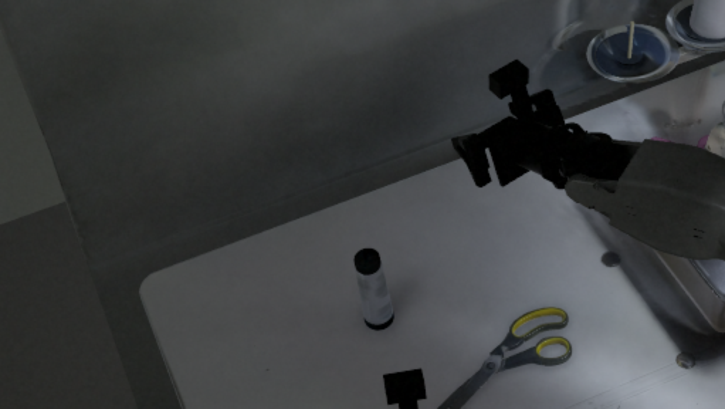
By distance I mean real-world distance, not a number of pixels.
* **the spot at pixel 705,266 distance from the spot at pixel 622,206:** 0.33m
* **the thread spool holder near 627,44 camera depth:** 1.96m
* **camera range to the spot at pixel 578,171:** 1.41m
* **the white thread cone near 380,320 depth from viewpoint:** 1.77m
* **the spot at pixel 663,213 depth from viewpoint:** 1.37m
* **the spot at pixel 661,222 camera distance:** 1.38m
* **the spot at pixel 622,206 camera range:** 1.39m
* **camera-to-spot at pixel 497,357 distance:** 1.73m
